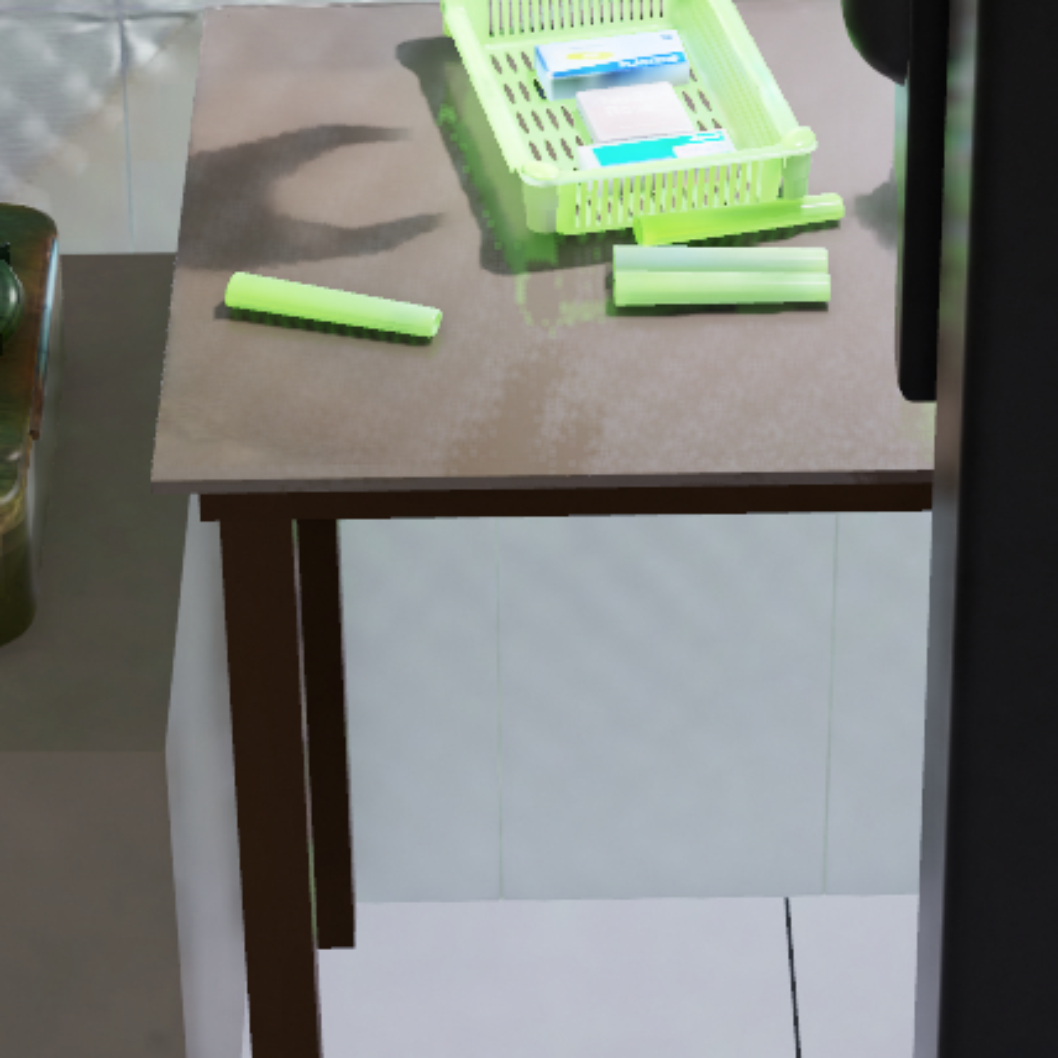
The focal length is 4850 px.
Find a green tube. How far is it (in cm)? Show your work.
Pixel: (705, 221)
Edges: (632, 232), (842, 202)
Size in pixels = sqrt((842 - 632)^2 + (232 - 202)^2) = 212 px
Real size: about 13.9 cm
Distance from the camera = focal length * real size / size in pixels = 4850 * 13.9 / 212 = 318.0 cm
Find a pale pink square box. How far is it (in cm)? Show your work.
Pixel: (621, 119)
Edges: (583, 118), (681, 106)
Size in pixels = sqrt((681 - 583)^2 + (118 - 106)^2) = 99 px
Real size: about 6.8 cm
Distance from the camera = focal length * real size / size in pixels = 4850 * 6.8 / 99 = 333.1 cm
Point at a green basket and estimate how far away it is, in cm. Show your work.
Pixel: (730, 92)
Edges: (482, 105), (763, 59)
Size in pixels = sqrt((763 - 482)^2 + (105 - 59)^2) = 285 px
Real size: about 19.8 cm
Distance from the camera = focal length * real size / size in pixels = 4850 * 19.8 / 285 = 336.9 cm
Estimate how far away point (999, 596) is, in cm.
256.5
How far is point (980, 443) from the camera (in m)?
2.513
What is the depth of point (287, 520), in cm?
300.3
